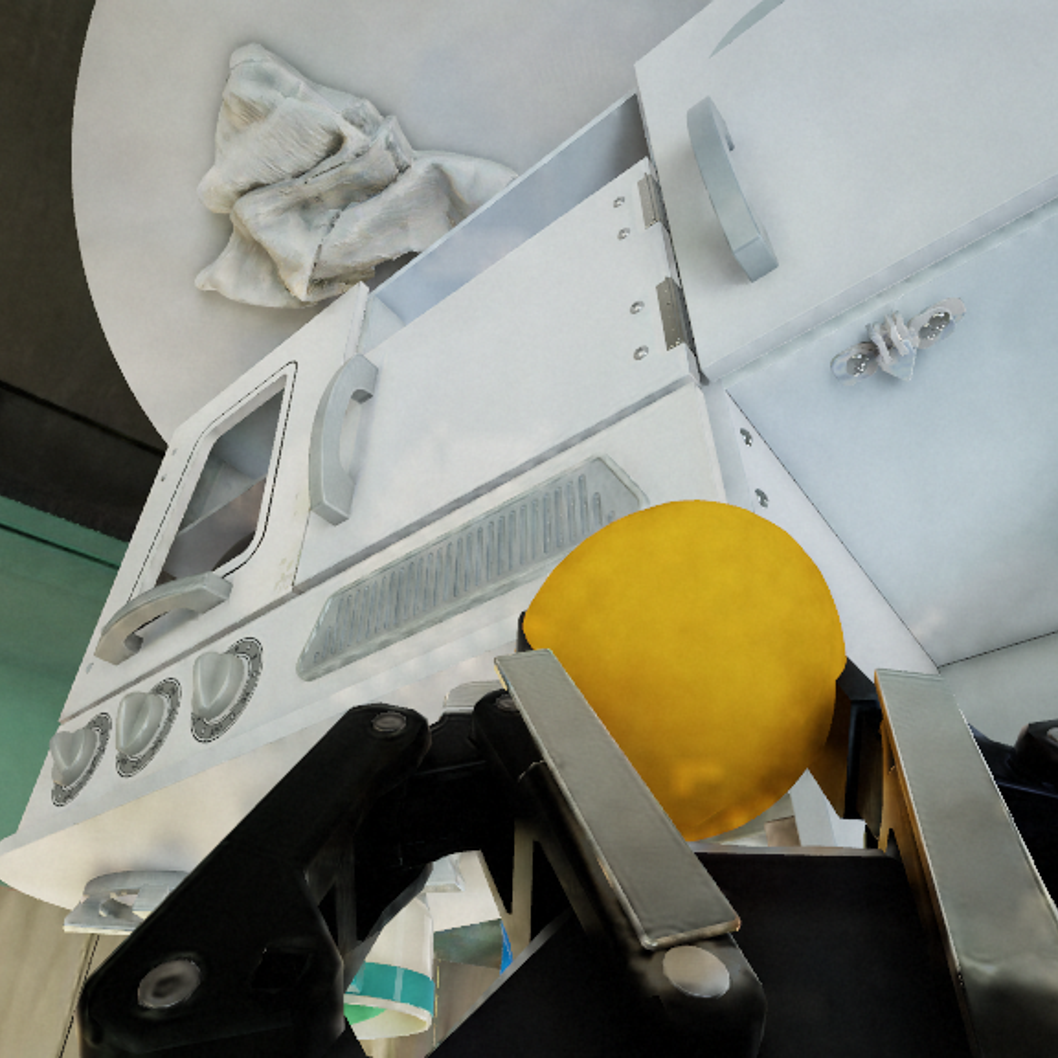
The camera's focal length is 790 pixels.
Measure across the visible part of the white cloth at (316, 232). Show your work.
Actual size: about 17.6 cm
Opposite edges: (280, 306), (377, 110)
Apparent size = sqrt((377 - 280)^2 + (306 - 110)^2) = 219 px
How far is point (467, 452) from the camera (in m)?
0.38
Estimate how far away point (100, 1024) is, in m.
0.07
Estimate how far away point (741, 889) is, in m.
0.09
